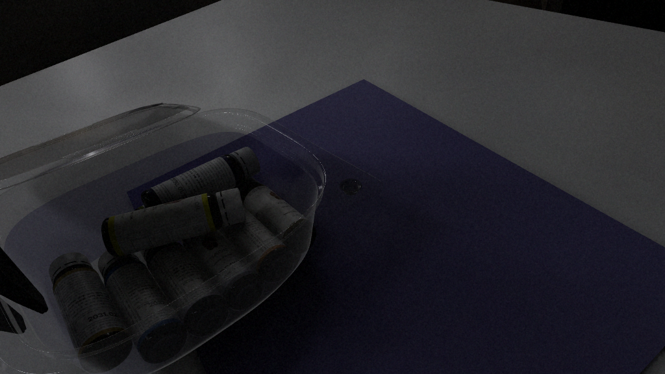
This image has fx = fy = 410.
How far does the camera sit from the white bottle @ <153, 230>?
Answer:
23.1 cm.
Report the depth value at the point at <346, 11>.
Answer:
60.3 cm.
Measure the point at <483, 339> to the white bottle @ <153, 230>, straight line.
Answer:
19.2 cm.
